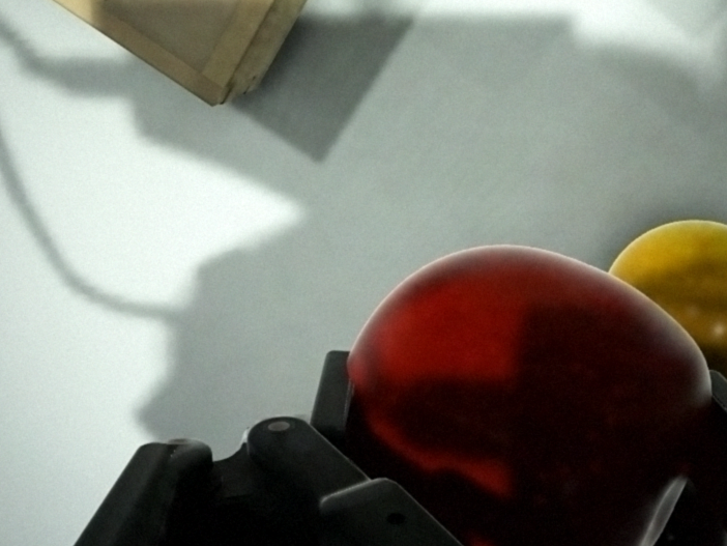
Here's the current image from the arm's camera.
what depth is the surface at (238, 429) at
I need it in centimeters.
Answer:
30.8 centimeters
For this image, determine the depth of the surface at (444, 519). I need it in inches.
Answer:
4.9 inches
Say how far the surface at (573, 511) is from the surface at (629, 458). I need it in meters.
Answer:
0.013 meters
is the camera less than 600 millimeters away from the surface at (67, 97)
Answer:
yes
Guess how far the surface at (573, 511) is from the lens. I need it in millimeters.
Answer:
115 millimeters
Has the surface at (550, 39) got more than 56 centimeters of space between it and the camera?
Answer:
no
